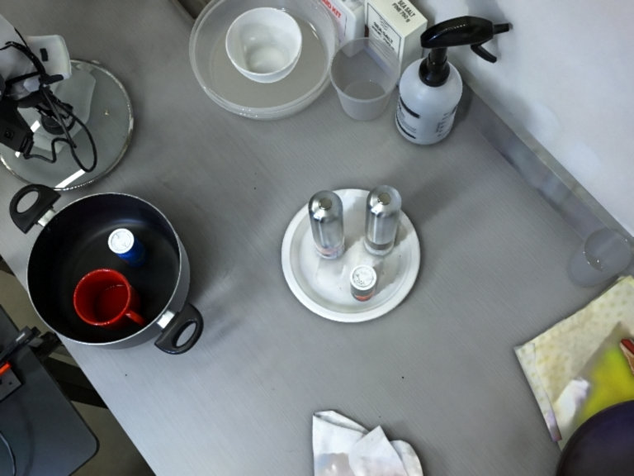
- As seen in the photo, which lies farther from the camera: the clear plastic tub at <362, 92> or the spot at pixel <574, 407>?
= clear plastic tub at <362, 92>
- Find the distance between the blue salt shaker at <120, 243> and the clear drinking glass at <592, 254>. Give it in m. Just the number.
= 0.77
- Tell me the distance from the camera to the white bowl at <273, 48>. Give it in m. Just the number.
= 1.36
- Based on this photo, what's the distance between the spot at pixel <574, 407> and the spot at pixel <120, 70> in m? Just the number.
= 0.98
